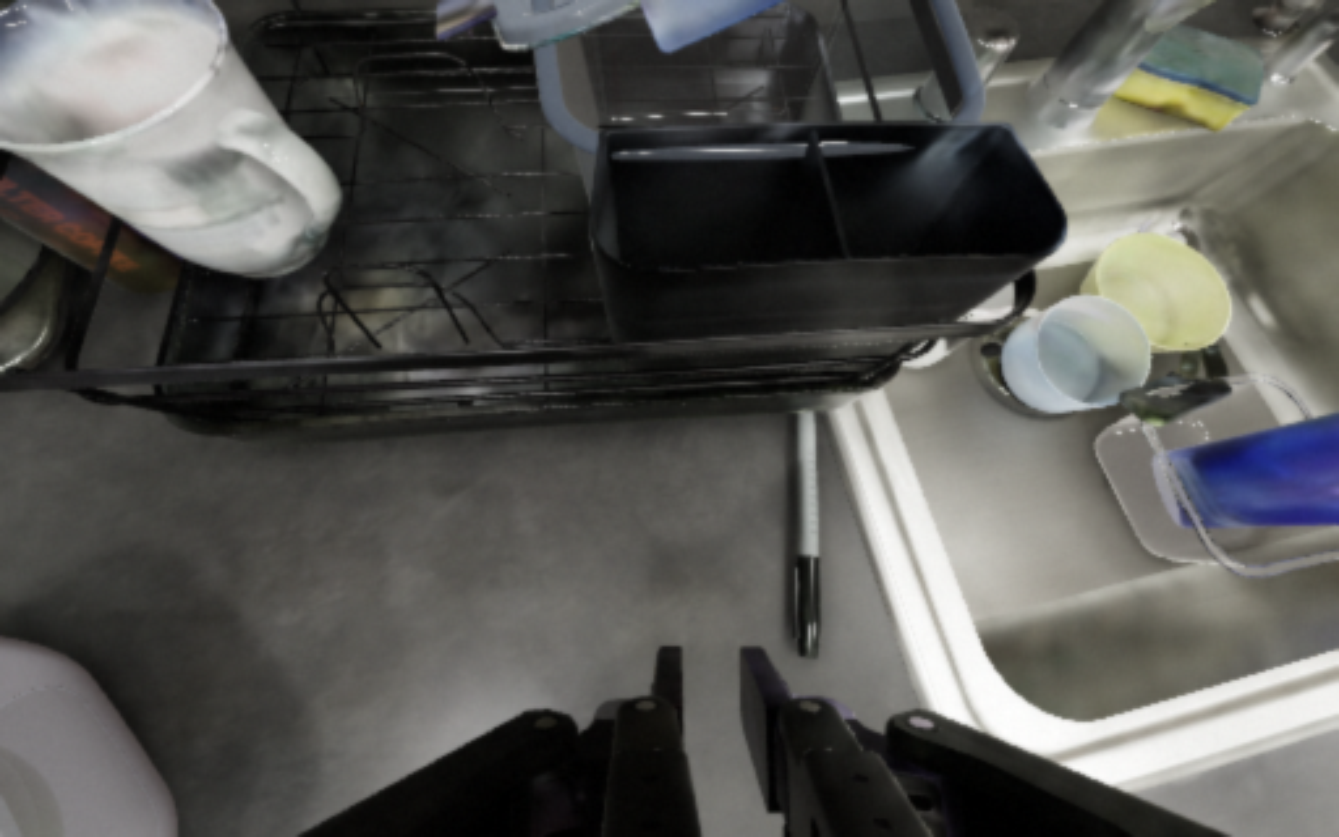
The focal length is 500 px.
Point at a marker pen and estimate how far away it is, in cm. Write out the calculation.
Pixel: (809, 521)
Endpoints: (806, 413), (806, 553)
Size in pixels = 553 - 413 = 140 px
True size ~ 7.9 cm
Distance = focal length * true size / size in pixels = 500 * 7.9 / 140 = 28.2 cm
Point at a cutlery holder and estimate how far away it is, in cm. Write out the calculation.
Pixel: (822, 218)
Endpoints: (588, 236), (1063, 213)
Size in pixels = sqrt((1063 - 588)**2 + (236 - 213)**2) = 476 px
True size ~ 15.5 cm
Distance = focal length * true size / size in pixels = 500 * 15.5 / 476 = 16.3 cm
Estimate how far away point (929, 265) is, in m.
0.151
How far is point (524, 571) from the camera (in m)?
0.264
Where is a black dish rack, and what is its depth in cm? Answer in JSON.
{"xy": [456, 359], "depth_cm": 16.8}
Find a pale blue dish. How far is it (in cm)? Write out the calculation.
Pixel: (1089, 338)
Endpoints: (1067, 298), (1083, 407)
Size in pixels = sqrt((1083 - 1067)**2 + (407 - 298)**2) = 110 px
True size ~ 10.1 cm
Distance = focal length * true size / size in pixels = 500 * 10.1 / 110 = 45.9 cm
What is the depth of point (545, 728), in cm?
8.9
